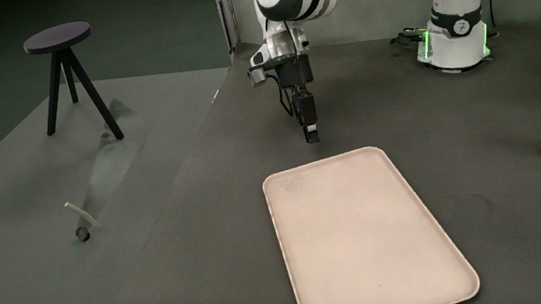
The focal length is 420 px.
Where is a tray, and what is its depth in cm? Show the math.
Location: (361, 201)
Edge pixels: (285, 263), (434, 218)
Apparent size = √((434 − 285)² + (263 − 218)²) = 156 px
Actual size ≈ 26.7 cm
Depth = focal length × actual size / apparent size = 420 × 26.7 / 156 = 71.9 cm
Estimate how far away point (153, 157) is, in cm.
231.4
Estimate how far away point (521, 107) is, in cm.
93.1
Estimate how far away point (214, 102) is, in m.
1.208
